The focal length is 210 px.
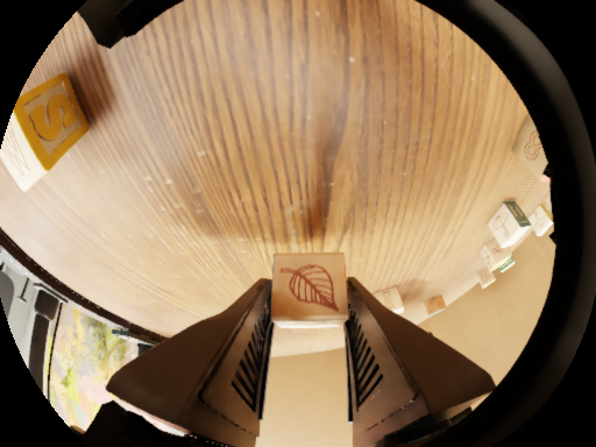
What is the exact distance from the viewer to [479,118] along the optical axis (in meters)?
0.07

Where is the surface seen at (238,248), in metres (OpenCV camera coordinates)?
(-0.037, 0.015, 0.126)

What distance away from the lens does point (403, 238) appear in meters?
0.14

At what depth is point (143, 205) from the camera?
8.8 cm

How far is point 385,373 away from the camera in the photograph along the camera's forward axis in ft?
0.14

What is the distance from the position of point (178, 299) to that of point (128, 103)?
0.19 meters

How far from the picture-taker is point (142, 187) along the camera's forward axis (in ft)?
0.26

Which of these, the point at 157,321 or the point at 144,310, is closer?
the point at 144,310

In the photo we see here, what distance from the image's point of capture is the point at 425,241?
0.15m

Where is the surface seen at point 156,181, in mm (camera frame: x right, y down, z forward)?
(-64, -19, 79)

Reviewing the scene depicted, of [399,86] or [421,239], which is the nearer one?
[399,86]

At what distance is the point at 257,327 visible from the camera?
0.07 metres

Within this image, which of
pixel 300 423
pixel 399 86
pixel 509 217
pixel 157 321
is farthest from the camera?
pixel 300 423

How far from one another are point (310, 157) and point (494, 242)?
10.05 inches

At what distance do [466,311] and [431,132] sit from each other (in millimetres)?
587

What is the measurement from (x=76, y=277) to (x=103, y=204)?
0.18 metres

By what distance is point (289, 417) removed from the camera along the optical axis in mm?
601
